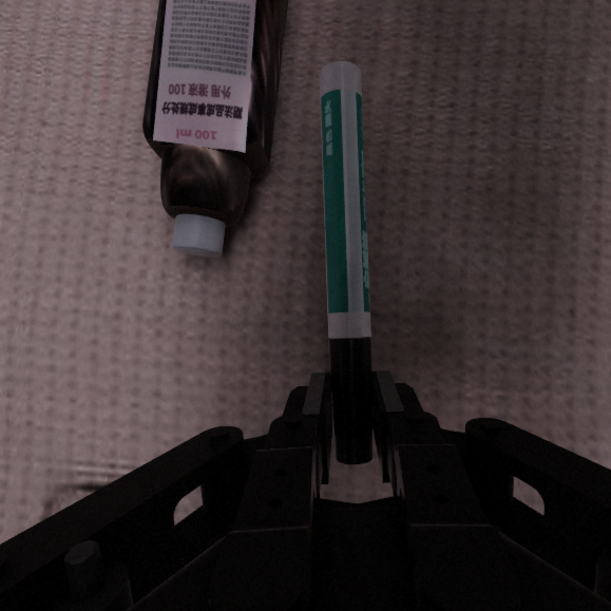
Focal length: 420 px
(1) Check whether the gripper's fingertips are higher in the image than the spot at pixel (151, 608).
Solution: yes
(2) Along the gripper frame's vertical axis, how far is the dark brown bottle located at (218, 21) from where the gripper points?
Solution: up 0.154 meters
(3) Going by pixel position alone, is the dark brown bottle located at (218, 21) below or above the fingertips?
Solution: above
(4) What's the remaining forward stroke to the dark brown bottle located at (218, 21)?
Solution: 0.073 meters
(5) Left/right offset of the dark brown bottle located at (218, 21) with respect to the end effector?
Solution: left 0.060 meters
